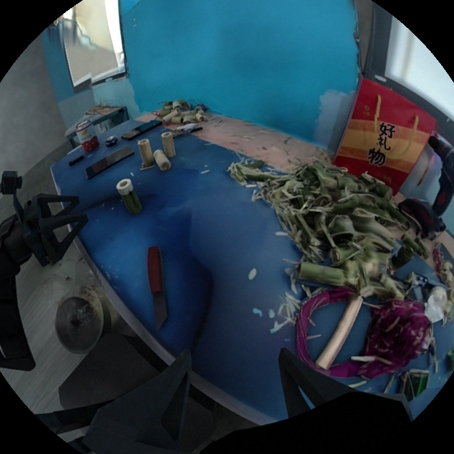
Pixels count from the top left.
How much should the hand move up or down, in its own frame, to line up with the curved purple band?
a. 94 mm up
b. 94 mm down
b. 94 mm down
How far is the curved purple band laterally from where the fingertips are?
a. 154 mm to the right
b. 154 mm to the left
a. 154 mm to the right
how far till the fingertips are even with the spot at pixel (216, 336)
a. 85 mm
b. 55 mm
a. 85 mm
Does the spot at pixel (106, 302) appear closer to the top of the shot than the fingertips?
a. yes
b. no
a. yes
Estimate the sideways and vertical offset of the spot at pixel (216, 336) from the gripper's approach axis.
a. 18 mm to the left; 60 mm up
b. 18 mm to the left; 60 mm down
b. 18 mm to the left; 60 mm down
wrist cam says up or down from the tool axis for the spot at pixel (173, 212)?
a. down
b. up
b. up
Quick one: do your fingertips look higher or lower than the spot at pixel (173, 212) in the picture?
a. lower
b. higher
a. lower
